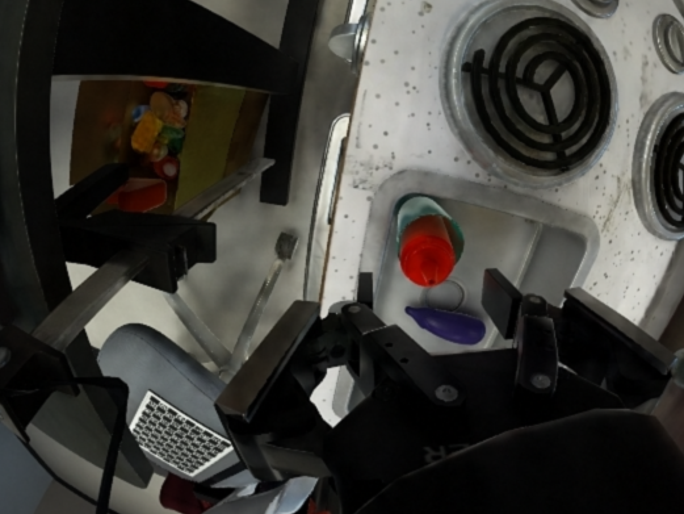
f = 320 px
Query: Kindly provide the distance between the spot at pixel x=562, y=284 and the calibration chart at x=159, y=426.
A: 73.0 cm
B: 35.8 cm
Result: A
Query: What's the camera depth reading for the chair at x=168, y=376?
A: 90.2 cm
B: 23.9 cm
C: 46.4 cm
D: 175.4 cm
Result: C
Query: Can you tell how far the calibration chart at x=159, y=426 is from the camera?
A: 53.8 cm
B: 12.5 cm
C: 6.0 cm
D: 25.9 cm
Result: A
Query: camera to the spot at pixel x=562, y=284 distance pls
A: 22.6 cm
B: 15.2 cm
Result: A
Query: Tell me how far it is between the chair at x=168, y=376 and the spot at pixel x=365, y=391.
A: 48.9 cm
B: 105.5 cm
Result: A
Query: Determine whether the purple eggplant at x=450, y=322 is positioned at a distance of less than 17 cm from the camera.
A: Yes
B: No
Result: B
